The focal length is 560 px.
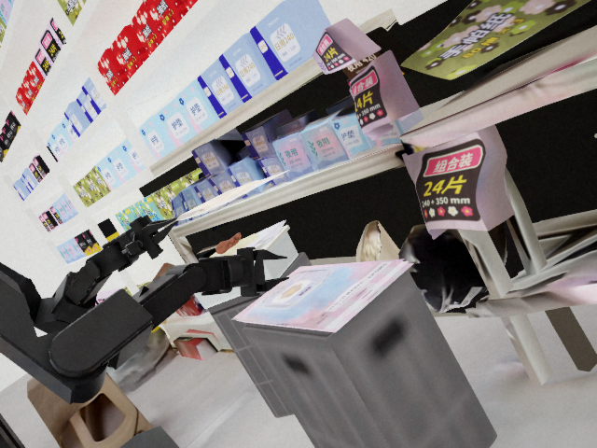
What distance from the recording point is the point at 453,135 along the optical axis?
3.678ft

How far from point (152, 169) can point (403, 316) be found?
4.814 feet

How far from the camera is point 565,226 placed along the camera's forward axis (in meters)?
1.42

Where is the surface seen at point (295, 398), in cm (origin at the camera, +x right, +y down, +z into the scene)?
(-0.8, 40.5, 131.2)

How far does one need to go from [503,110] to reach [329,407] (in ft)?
2.24

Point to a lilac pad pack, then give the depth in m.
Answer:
(466,196), 1.119 m

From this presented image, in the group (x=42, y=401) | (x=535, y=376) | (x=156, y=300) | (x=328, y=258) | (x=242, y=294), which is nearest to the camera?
(x=156, y=300)

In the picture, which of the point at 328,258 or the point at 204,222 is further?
the point at 328,258

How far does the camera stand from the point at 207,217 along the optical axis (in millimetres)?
2047

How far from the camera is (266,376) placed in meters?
1.74

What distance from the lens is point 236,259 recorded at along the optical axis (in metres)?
1.14

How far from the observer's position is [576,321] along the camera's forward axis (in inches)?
50.15

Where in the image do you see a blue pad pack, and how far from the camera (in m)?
[262, 140], 1.657 m

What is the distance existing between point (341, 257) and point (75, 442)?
121.4 centimetres

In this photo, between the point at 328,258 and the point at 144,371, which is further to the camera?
the point at 144,371

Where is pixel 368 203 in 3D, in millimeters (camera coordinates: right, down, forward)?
(255, -73, 2039)

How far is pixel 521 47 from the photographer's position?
4.458ft

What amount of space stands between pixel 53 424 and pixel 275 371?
3.704ft

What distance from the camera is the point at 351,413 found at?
1.11 meters
